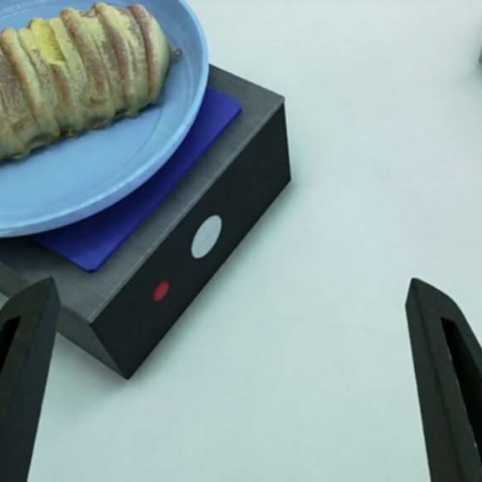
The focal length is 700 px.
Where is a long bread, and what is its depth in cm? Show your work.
Location: (66, 84)
Edge pixels: (7, 27), (50, 146)
Span in pixels = sqrt((50 - 7)**2 + (146 - 27)**2) = 127 px
True span ~ 6.5 cm
Depth = focal length * true span / span in pixels = 700 * 6.5 / 127 = 35.8 cm
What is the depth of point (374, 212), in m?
0.43
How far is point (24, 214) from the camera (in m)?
0.35
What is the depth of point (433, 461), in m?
0.12
